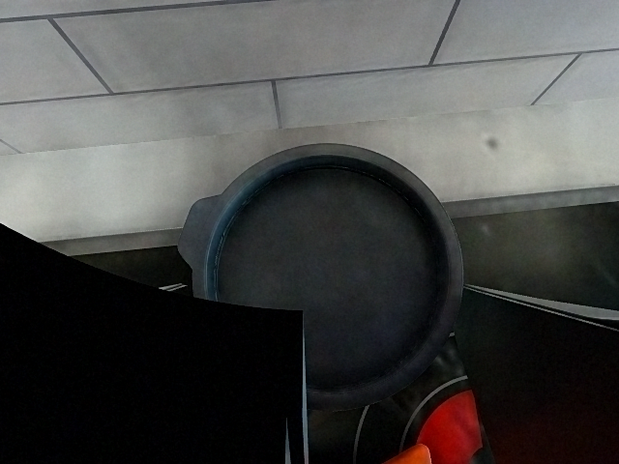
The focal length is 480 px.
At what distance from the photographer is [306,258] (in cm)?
12.0

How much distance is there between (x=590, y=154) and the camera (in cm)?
17.9

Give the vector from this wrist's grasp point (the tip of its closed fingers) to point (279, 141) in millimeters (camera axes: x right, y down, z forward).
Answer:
(-15, -52, 45)

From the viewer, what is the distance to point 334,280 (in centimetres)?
11.9

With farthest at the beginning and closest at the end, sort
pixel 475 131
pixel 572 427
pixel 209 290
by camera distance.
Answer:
pixel 475 131 > pixel 209 290 > pixel 572 427

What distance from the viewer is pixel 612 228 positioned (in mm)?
169

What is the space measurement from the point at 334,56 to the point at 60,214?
4.43 inches

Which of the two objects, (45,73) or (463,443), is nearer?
(45,73)

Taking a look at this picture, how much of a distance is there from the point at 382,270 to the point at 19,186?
0.139 meters

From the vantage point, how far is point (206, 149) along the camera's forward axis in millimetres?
181

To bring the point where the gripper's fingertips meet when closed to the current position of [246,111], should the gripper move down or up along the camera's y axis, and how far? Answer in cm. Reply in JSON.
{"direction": "up", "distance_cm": 6.0}

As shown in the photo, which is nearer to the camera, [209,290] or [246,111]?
[209,290]

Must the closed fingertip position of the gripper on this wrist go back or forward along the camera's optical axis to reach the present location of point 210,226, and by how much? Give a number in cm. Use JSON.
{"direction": "back", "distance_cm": 2.2}

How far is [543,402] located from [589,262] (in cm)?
10.2

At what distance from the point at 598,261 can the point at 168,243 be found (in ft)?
0.492

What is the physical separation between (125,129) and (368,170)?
9.5cm

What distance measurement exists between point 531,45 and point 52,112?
149 mm

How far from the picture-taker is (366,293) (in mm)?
118

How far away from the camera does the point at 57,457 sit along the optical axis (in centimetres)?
2.6

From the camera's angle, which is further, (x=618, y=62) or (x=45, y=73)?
(x=618, y=62)

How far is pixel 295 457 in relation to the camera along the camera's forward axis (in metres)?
0.019

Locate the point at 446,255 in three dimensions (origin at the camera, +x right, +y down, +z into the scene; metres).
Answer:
(0.032, 0.006, 0.113)

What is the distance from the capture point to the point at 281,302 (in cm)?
11.8

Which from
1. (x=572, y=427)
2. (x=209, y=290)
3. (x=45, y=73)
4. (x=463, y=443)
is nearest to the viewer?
(x=572, y=427)

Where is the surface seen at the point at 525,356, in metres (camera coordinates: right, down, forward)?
(0.041, 0.023, 0.090)

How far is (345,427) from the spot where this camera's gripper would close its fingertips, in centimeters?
5.0

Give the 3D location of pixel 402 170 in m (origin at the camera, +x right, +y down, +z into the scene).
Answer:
(0.023, -0.015, 0.117)
